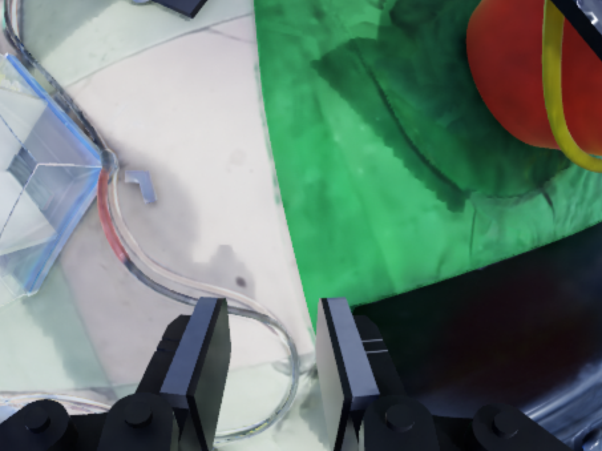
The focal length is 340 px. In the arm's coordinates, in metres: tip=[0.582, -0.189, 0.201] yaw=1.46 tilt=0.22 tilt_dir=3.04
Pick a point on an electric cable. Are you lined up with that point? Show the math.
Electric cable: at (116, 241)
Going straight down, the gripper lands at: (278, 233)
Offset right in the image ≈ -0.107 m
Offset up in the image ≈ 0.004 m
Image right, in the arm's axes = (cos(yaw), sin(yaw)) = (cos(1.46), sin(1.46)) = (0.111, 0.994)
Image up, in the arm's axes = (-sin(yaw), cos(yaw)) = (-0.994, 0.111)
Move = offset right × image right + offset up × image up = -0.107 × (0.111, 0.994) + 0.004 × (-0.994, 0.111) = (-0.016, -0.106) m
Goal = tip + move = (0.582, -0.189) + (-0.016, -0.106) = (0.566, -0.295) m
Distance to move = √((-0.016)² + (-0.106)²) = 0.107 m
Lined up (within 0.02 m)? 0.107 ≥ 0.02, so no
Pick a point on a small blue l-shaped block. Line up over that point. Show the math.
Small blue l-shaped block: at (132, 176)
Going straight down, the gripper lands at: (278, 233)
Offset right in the image ≈ -0.121 m
Offset up in the image ≈ 0.048 m
Image right, in the arm's axes = (cos(yaw), sin(yaw)) = (cos(1.46), sin(1.46)) = (0.111, 0.994)
Image up, in the arm's axes = (-sin(yaw), cos(yaw)) = (-0.994, 0.111)
Move = offset right × image right + offset up × image up = -0.121 × (0.111, 0.994) + 0.048 × (-0.994, 0.111) = (-0.061, -0.115) m
Goal = tip + move = (0.582, -0.189) + (-0.061, -0.115) = (0.521, -0.304) m
Distance to move = √((-0.061)² + (-0.115)²) = 0.130 m
Lined up before moving (within 0.02 m)? 0.130 ≥ 0.02, so no
